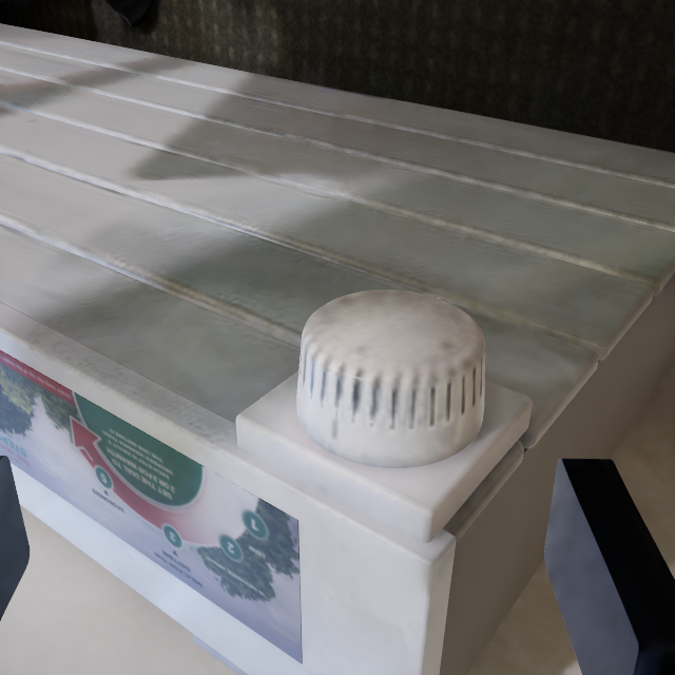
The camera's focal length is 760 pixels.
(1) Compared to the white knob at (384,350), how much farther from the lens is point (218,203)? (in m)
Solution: roughly 0.224 metres
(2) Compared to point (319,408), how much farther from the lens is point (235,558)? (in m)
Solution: roughly 0.048 metres
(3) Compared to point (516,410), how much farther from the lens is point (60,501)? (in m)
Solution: roughly 0.110 metres
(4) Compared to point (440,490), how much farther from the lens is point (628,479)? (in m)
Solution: roughly 0.217 metres
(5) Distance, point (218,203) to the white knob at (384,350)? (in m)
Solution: roughly 0.255 metres
